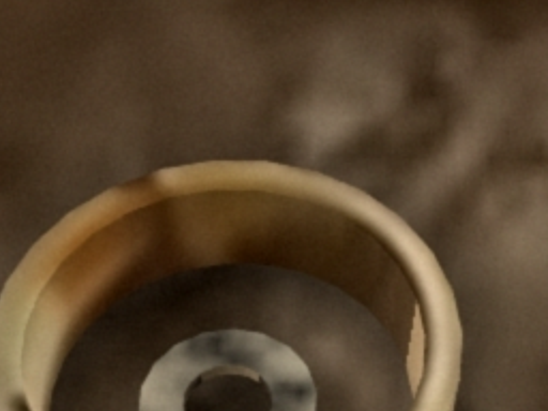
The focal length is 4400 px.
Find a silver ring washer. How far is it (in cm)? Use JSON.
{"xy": [296, 399], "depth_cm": 41.8}
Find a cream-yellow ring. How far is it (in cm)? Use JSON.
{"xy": [54, 311], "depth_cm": 42.0}
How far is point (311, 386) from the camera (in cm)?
41.9
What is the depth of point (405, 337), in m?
0.42
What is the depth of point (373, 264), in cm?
42.0
